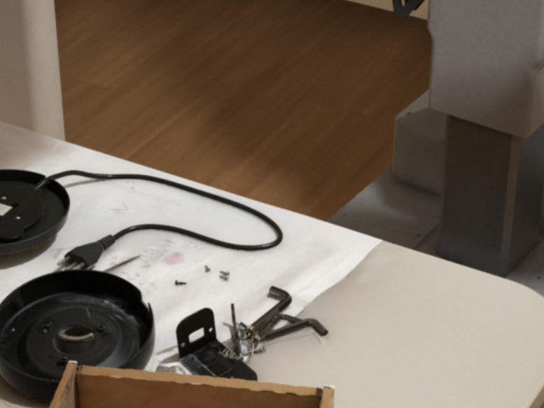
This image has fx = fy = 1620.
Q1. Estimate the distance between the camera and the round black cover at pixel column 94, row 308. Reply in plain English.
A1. 1.55 m from the camera.

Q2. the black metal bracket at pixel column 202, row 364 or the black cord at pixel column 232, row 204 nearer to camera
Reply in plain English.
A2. Going with the black metal bracket.

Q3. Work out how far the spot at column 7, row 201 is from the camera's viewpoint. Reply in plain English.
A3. Depth: 1.69 m.

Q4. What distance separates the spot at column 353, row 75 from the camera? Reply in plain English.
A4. Roughly 3.52 m.

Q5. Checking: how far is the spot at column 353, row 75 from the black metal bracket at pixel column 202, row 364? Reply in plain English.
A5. Roughly 2.08 m.

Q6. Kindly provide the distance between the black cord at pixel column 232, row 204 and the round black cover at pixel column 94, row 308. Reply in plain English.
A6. Straight line: 0.25 m.

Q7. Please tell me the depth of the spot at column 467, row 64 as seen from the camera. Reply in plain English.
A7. Estimated at 2.30 m.

